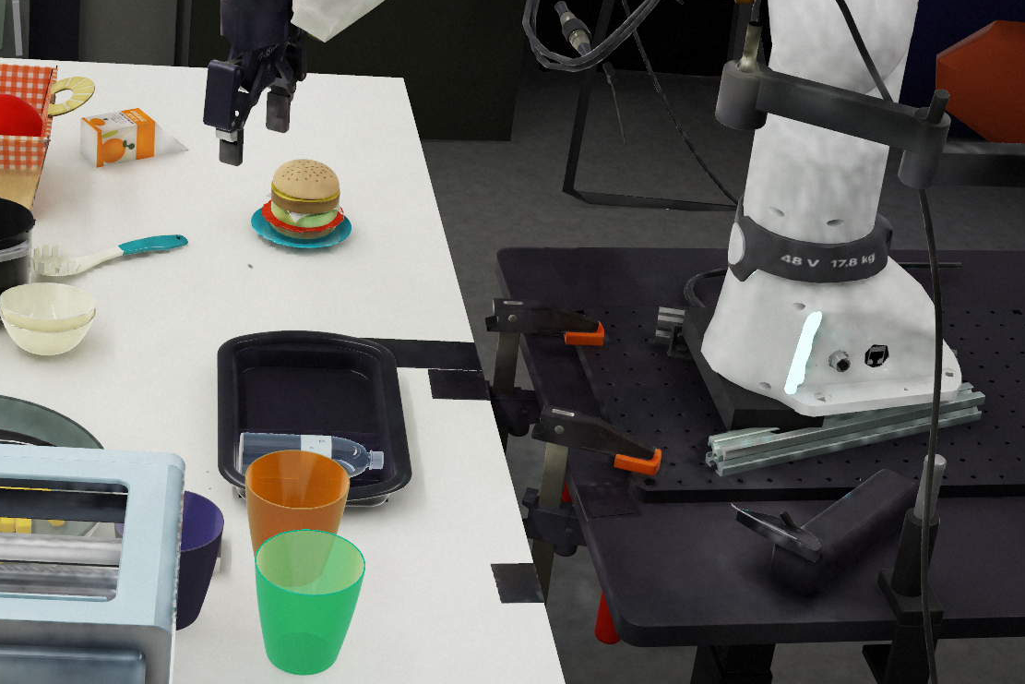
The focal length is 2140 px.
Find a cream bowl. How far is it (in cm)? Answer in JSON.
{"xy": [42, 314], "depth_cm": 189.1}
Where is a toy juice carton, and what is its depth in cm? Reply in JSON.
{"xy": [102, 134], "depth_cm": 218.6}
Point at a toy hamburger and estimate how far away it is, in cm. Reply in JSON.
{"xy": [312, 191], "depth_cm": 207.9}
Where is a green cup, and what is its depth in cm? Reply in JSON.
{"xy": [310, 633], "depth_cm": 149.1}
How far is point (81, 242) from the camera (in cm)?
205.5
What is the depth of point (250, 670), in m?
1.521
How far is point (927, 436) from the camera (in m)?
1.840
